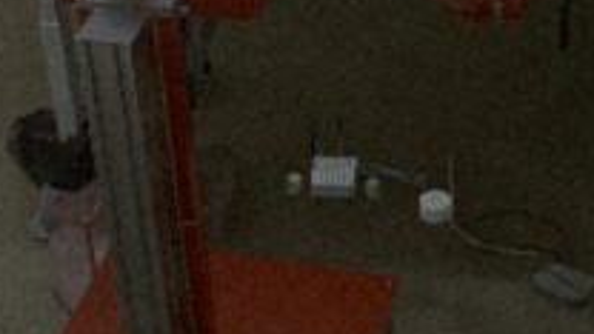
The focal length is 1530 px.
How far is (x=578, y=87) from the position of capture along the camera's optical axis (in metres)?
3.769

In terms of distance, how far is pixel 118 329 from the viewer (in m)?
2.774

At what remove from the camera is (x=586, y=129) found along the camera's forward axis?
3.633 meters

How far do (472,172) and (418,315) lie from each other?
1.598 ft

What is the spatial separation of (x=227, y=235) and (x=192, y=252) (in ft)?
3.477

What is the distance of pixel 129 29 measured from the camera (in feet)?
6.704

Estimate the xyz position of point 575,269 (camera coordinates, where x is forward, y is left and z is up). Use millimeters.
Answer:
(3255, -577, -214)

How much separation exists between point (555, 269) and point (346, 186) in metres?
0.520

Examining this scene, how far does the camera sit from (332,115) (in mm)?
3728

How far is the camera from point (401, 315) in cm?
316.9

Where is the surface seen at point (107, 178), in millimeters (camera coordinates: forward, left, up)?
(2175, 271, -17)

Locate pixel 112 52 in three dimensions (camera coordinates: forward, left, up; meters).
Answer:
(2.030, 0.246, 0.153)

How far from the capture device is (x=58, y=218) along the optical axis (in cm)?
338.3

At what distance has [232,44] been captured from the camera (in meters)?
4.001

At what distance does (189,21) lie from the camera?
83.85 inches
